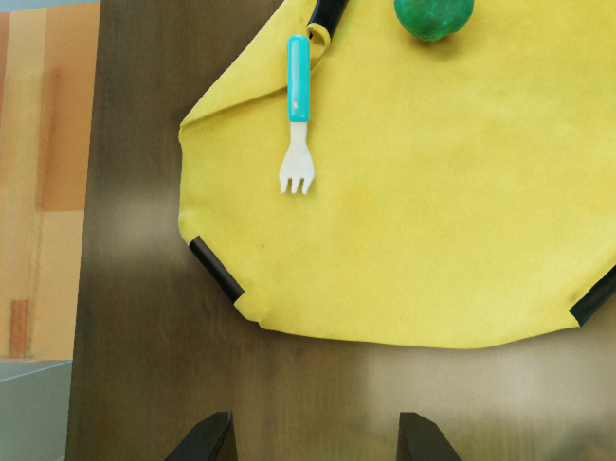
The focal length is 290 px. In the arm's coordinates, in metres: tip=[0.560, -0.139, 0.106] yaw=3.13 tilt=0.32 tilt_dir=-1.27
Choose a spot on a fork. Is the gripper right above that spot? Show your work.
Fork: pixel (299, 151)
Going straight down, the gripper lands at: (340, 368)
Error right in the picture ≈ -0.026 m
Error up in the picture ≈ 0.136 m
Picture right, in the arm's axes = (cos(yaw), sin(yaw)) = (cos(3.13), sin(3.13)) = (-1.000, 0.012)
Picture up, in the arm's axes = (-sin(yaw), cos(yaw)) = (-0.012, -1.000)
Move = error right × picture right + error up × picture up = -0.026 × (-1.000, 0.012) + 0.136 × (-0.012, -1.000) = (0.024, -0.136) m
Goal = tip + move = (0.560, -0.139) + (0.024, -0.136) = (0.584, -0.275) m
Distance to move = √(0.024² + (-0.136)²) = 0.138 m
Lined up (within 0.02 m)? 0.138 ≥ 0.02, so no
